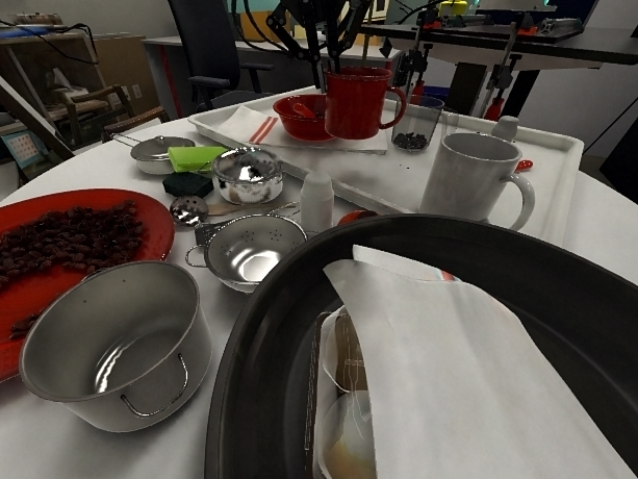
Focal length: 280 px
The white mug at x=475, y=183 lies at roughly thirty centimetres from the camera.
The camera is separated from the gray metal container at x=118, y=324 by twenty-two centimetres.
Of the red mug at x=361, y=117 and the office chair at x=202, y=26, the camera is farther from the office chair.
In this image, the depth of the surface at x=479, y=260 is roughly twenty-eight centimetres.
The camera is separated from the surface at x=270, y=22 by thirty centimetres.
The nearer to the camera, of the surface at x=504, y=302 and the surface at x=438, y=330, is the surface at x=438, y=330.
